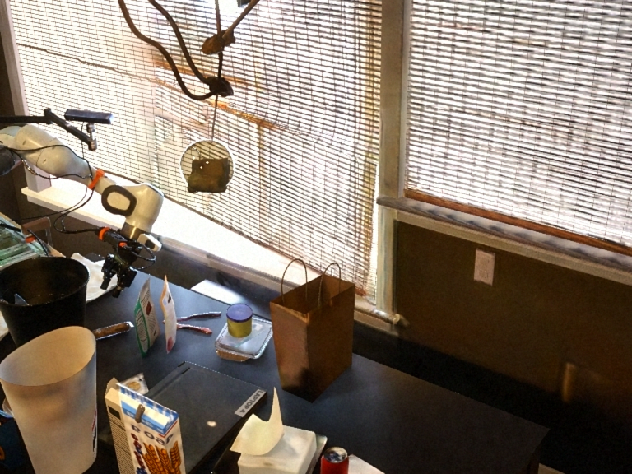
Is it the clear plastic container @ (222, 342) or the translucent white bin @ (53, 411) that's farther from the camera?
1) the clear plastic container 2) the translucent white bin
1
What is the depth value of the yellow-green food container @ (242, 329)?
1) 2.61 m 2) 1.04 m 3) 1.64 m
1
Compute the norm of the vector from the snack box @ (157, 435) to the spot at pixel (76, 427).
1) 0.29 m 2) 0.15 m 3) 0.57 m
1
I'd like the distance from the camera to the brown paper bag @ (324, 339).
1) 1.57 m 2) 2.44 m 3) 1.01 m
2
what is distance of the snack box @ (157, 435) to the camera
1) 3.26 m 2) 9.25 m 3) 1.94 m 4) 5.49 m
3
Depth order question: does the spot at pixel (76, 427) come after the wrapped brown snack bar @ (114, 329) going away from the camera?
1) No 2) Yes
1
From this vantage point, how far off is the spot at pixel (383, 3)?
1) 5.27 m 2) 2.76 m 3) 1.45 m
2
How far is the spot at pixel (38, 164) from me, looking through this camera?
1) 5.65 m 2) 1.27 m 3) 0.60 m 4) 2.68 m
4
